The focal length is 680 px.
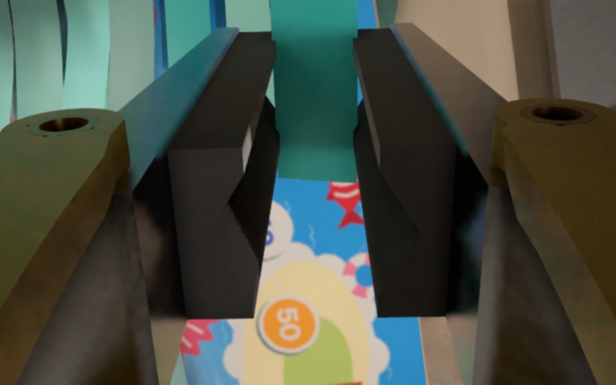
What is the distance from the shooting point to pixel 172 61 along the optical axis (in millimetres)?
231

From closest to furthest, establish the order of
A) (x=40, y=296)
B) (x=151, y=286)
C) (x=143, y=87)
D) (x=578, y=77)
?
1. (x=40, y=296)
2. (x=151, y=286)
3. (x=143, y=87)
4. (x=578, y=77)

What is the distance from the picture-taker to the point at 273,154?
115mm

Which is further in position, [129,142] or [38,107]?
[38,107]

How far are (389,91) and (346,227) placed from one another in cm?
15.2

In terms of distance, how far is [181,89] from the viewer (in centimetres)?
8.6

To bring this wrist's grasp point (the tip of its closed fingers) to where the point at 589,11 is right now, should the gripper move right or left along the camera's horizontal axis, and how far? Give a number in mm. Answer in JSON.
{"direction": "right", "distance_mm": 201}

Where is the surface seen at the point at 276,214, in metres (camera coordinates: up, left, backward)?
(-0.008, 0.011, -0.236)

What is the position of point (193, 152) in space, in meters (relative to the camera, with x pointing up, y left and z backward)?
(0.004, 0.011, -0.068)

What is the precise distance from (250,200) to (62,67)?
16.9 centimetres

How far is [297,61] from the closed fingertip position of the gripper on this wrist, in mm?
10

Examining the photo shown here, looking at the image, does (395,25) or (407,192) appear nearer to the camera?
(407,192)

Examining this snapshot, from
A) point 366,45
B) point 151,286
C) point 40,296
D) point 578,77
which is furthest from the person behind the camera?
point 578,77

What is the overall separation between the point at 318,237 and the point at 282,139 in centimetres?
11.2

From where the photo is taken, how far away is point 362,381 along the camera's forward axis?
0.239m

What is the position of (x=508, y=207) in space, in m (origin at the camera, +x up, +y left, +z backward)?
(-0.001, -0.016, -0.054)

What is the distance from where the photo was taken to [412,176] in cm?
6.8

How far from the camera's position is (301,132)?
0.127 m

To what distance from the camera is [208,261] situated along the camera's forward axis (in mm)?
73

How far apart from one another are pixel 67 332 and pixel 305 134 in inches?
2.92

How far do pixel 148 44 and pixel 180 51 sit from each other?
0.011 m

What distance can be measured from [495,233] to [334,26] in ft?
0.238

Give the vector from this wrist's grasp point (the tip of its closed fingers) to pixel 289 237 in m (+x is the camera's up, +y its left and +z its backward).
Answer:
(-0.037, 0.008, -0.105)

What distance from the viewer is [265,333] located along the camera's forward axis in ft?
0.784

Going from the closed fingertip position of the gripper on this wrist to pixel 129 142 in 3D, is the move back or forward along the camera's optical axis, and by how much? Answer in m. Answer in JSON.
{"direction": "back", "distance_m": 0.064}

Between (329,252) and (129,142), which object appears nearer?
(129,142)

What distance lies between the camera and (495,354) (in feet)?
0.195
